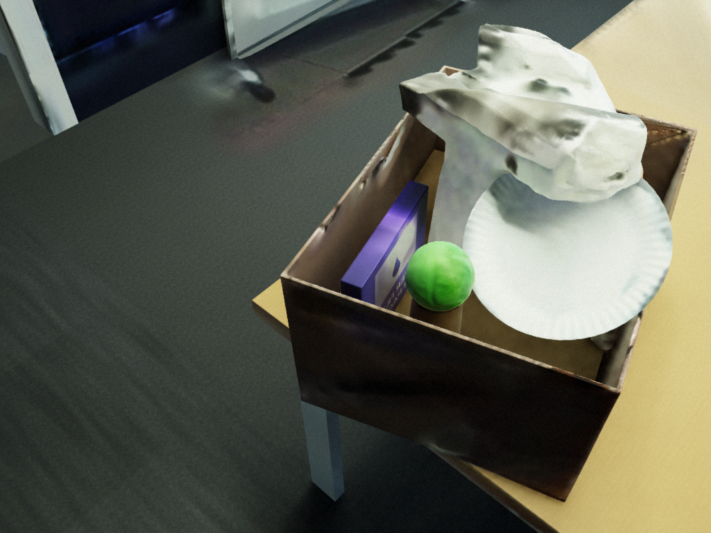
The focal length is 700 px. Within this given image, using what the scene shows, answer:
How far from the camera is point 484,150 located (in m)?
0.83

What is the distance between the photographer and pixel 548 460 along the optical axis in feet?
2.68

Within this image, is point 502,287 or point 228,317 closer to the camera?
point 502,287

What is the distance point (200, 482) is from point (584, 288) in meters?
1.21

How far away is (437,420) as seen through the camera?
86.5cm

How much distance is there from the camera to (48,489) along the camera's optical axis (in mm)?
1680

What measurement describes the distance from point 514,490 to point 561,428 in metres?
0.17

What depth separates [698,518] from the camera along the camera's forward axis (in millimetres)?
858

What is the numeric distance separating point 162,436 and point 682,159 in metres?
1.36

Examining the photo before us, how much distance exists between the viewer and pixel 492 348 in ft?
2.34

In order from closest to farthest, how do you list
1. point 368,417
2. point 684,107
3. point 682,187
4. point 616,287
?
point 616,287, point 368,417, point 682,187, point 684,107

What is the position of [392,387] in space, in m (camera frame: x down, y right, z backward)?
(0.147, 0.046, -0.853)

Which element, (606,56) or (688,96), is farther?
(606,56)

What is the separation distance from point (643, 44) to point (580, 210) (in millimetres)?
992

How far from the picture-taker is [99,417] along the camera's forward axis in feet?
5.93

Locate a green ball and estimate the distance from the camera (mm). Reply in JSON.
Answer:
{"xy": [437, 284], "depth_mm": 754}

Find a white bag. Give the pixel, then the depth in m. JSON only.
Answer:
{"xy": [571, 122], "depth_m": 0.726}

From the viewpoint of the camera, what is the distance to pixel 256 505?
164.2cm

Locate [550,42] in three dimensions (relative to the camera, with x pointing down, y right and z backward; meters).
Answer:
(-0.303, 0.263, -0.941)
